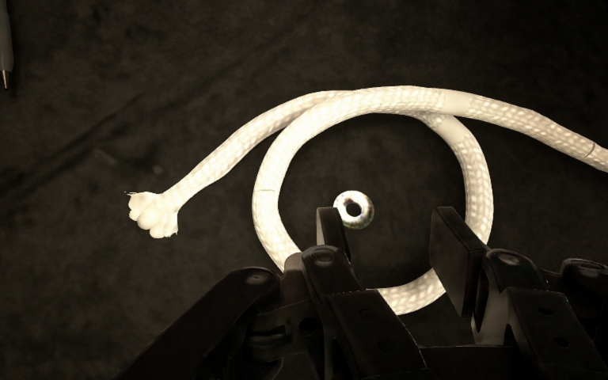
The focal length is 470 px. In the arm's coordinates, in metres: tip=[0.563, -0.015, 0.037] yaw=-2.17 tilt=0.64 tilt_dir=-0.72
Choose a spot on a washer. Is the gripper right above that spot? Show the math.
Washer: pixel (345, 199)
Where the gripper would land: (345, 270)
Error right in the image: about 0.001 m
Error up in the image: about 0.037 m
Image right, in the arm's axes = (cos(yaw), sin(yaw)) = (cos(-2.17), sin(-2.17)) = (-0.564, -0.826)
Image up, in the arm's axes = (-sin(yaw), cos(yaw)) = (0.826, -0.564)
Move = error right * image right + error up * image up = 0.001 * (-0.564, -0.826) + 0.037 * (0.826, -0.564) = (0.030, -0.022) m
Target = tip + move = (0.563, -0.015) + (0.030, -0.022) = (0.593, -0.037) m
Length of the move = sqrt(0.030^2 + (-0.022)^2) = 0.037 m
Lined up (within 0.02 m)? 0.037 >= 0.02, so no
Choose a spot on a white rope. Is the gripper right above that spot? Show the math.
White rope: pixel (305, 108)
Where the gripper would land: (345, 270)
Error right in the image: about -0.020 m
Error up in the image: about 0.087 m
Image right, in the arm's axes = (cos(yaw), sin(yaw)) = (cos(-2.17), sin(-2.17)) = (-0.564, -0.826)
Image up, in the arm's axes = (-sin(yaw), cos(yaw)) = (0.826, -0.564)
Move = error right * image right + error up * image up = -0.020 * (-0.564, -0.826) + 0.087 * (0.826, -0.564) = (0.083, -0.033) m
Target = tip + move = (0.563, -0.015) + (0.083, -0.033) = (0.646, -0.048) m
Length of the move = sqrt(0.083^2 + (-0.033)^2) = 0.089 m
Lined up (within 0.02 m)? 0.089 >= 0.02, so no
